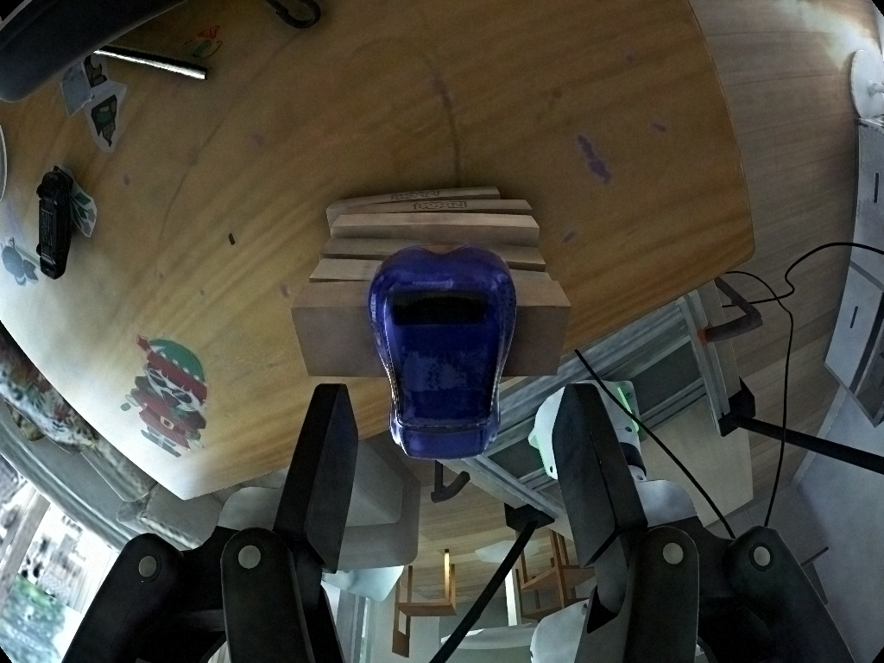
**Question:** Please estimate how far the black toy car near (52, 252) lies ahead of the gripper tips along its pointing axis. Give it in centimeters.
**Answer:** 8.6 centimetres.

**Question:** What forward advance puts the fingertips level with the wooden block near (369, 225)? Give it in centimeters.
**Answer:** About 6.2 centimetres.

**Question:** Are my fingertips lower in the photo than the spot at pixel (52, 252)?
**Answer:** Yes.

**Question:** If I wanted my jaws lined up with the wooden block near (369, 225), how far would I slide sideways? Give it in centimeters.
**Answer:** Best guess: 2.9 centimetres left.

